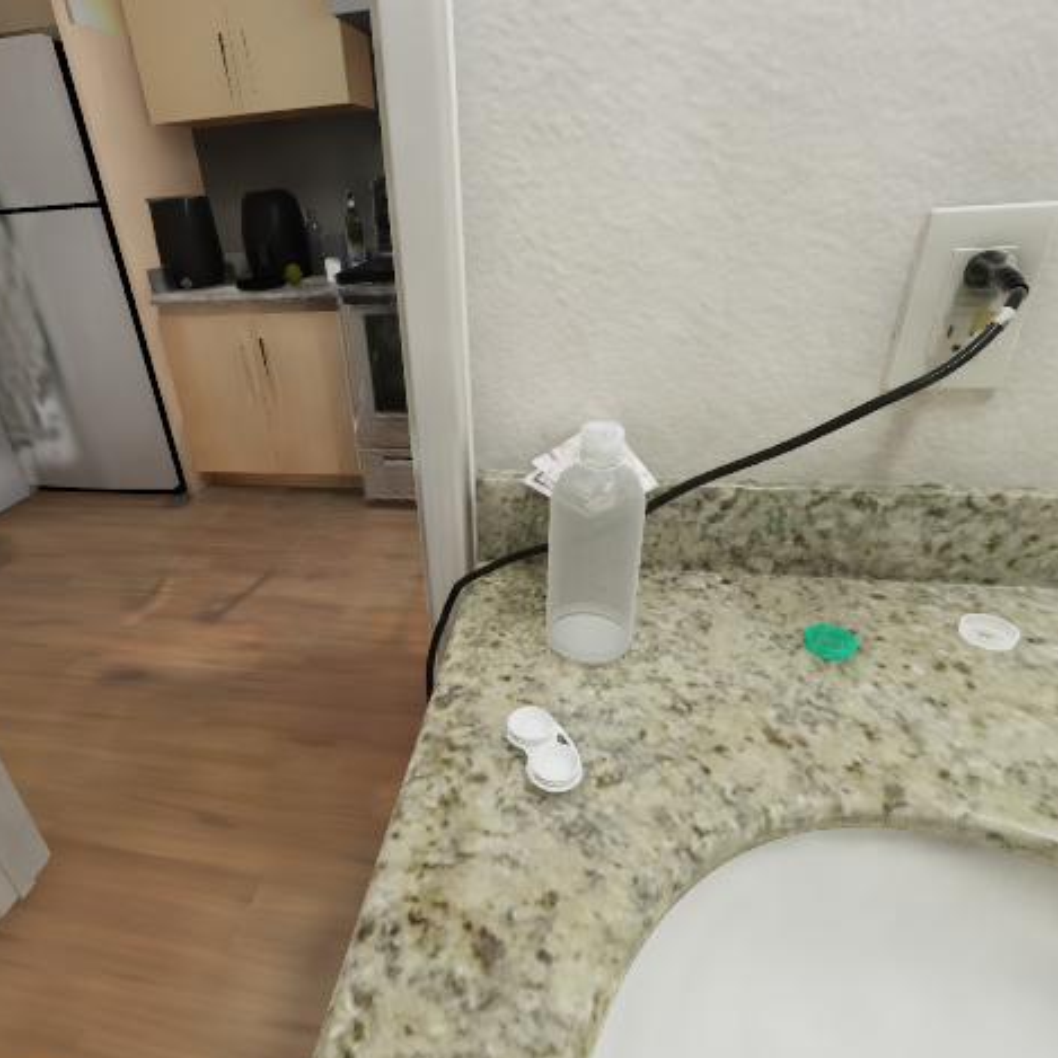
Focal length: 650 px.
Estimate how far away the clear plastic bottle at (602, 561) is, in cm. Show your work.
Real size ~ 5.9 cm
Edge pixels: (548, 560), (640, 562)
Apparent size = sqrt((640 - 548)**2 + (562 - 560)**2) = 92 px
Distance = focal length * real size / apparent size = 650 * 5.9 / 92 = 41.7 cm
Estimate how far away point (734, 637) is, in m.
0.468
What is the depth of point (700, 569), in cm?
54.5
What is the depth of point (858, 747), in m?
0.373
